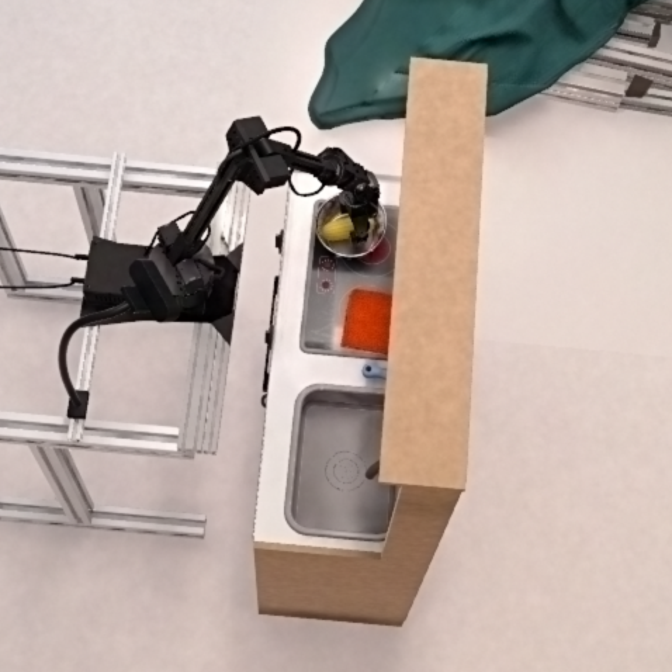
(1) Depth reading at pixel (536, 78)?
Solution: 298cm
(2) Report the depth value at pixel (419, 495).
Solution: 182cm
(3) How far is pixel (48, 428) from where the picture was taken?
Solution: 221cm
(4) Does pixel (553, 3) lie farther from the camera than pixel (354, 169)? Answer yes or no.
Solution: yes
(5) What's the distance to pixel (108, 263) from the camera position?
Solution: 221cm
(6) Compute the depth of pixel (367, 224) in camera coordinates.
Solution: 229cm
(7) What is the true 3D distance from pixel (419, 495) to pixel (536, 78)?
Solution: 142cm
